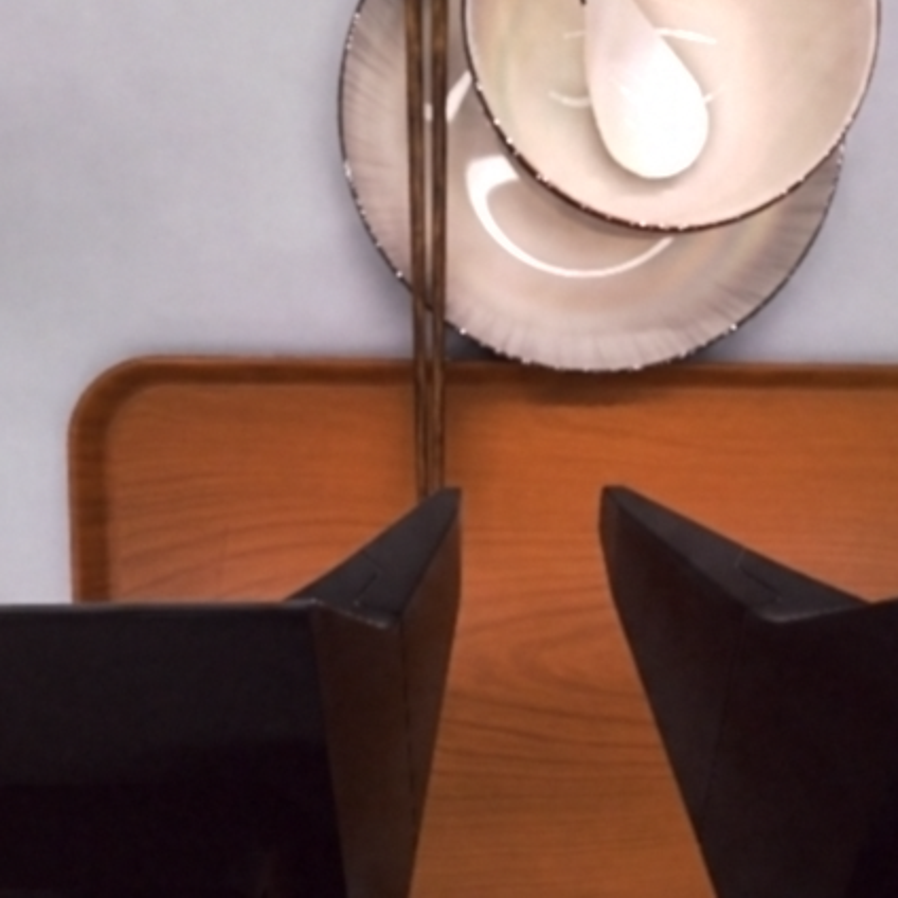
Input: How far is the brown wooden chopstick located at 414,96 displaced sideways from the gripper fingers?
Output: 1.2 in to the left
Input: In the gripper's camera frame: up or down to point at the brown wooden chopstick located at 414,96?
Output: Up
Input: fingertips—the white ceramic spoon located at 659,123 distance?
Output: 6.9 in
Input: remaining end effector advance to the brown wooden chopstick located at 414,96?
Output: 4.8 in
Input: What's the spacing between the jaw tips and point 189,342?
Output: 7.1 in
